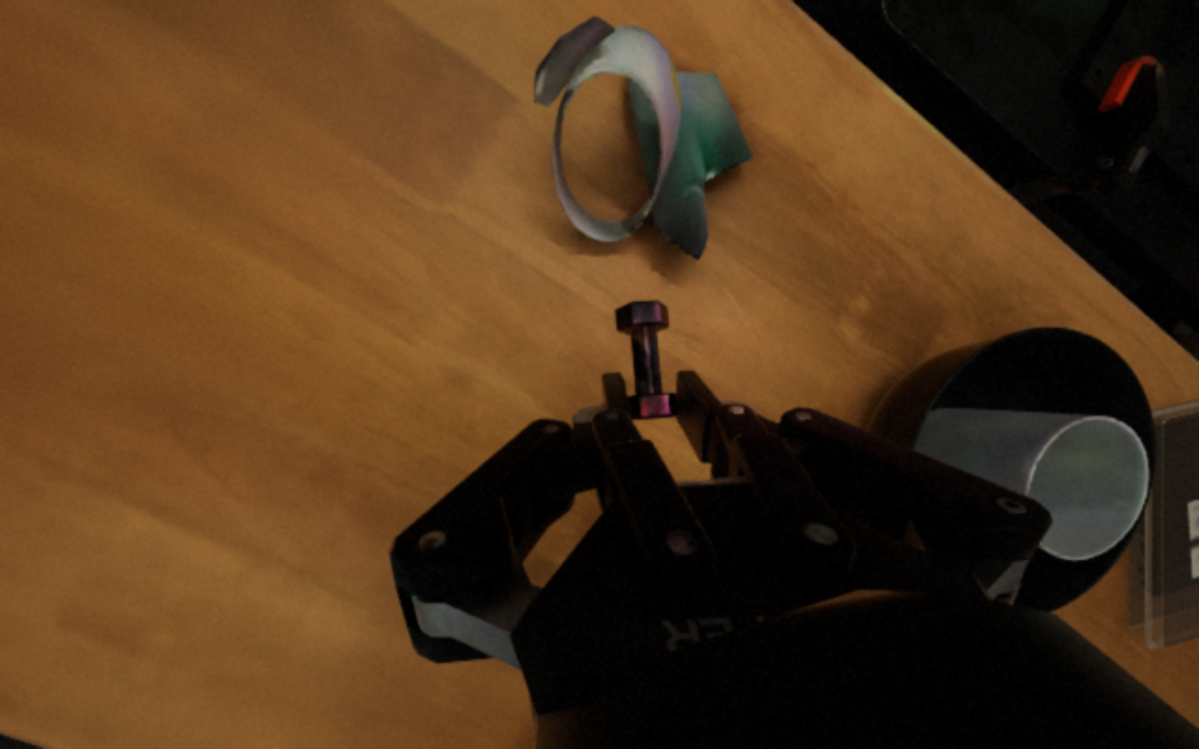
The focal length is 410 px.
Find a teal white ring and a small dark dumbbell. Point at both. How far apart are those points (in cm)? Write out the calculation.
Teal white ring: at (690, 148), depth ≈ 22.9 cm
Small dark dumbbell: at (643, 336), depth ≈ 16.9 cm
Difference across the image ≈ 11.4 cm
Depth difference = 22.9 - 16.9 = 6.0 cm
Total distance = √(difference across the image² + depth difference²) = √(11.4² + 6.0²) = 12.9 cm
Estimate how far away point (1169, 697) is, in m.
0.361
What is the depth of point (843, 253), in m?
0.275
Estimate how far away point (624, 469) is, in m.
0.093
